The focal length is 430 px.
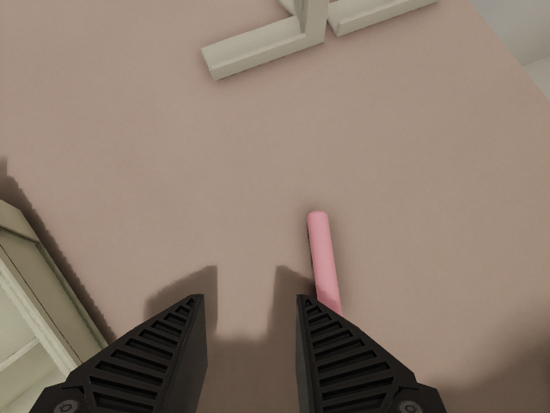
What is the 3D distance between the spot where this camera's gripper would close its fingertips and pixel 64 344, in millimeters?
77

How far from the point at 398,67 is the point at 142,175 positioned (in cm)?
16.5

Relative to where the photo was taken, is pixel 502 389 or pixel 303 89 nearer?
pixel 502 389

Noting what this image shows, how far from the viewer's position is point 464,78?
0.26m

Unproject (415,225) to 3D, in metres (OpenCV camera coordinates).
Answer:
(0.075, 0.010, 0.229)

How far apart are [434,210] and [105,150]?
0.19m

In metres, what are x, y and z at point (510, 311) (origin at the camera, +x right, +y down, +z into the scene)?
(0.117, 0.052, 0.214)

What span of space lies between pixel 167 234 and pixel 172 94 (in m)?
0.09

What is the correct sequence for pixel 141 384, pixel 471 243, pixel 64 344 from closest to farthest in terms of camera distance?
1. pixel 141 384
2. pixel 64 344
3. pixel 471 243

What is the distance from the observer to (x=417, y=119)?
0.822 ft

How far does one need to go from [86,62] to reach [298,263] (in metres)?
0.18

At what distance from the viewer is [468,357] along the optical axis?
0.680 ft

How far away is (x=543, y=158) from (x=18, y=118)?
0.993ft

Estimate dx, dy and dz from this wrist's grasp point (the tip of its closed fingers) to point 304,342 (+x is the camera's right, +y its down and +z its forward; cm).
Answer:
(1.6, -0.5, -2.7)

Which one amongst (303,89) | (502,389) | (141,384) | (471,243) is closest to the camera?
(141,384)

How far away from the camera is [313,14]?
0.24m

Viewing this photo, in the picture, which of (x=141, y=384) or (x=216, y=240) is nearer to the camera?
(x=141, y=384)

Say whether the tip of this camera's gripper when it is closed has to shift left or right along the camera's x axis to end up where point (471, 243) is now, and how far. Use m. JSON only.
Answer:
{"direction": "right", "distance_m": 0.111}

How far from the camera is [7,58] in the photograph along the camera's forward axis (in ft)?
0.88

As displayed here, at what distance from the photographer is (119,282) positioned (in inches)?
8.68

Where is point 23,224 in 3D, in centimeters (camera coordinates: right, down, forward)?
(-12.8, 0.9, 22.0)

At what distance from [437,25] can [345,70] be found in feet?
0.23

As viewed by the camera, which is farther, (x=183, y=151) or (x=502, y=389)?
(x=183, y=151)

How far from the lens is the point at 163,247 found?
0.23 meters

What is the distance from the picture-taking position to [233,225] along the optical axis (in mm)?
230

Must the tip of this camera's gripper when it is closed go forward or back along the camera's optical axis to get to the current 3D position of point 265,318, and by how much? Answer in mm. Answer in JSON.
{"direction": "forward", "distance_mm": 74}

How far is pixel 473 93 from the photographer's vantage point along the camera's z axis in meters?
0.26
